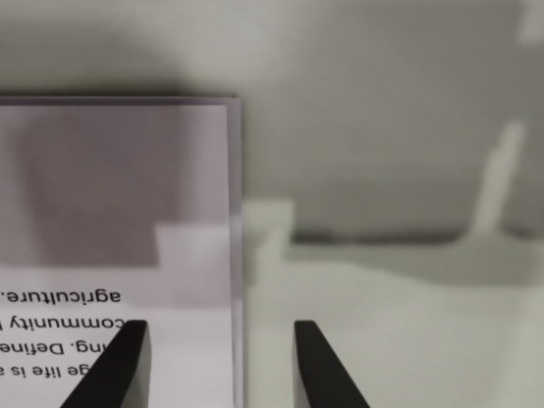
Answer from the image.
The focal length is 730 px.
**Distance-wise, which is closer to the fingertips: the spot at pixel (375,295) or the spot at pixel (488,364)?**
The spot at pixel (375,295)

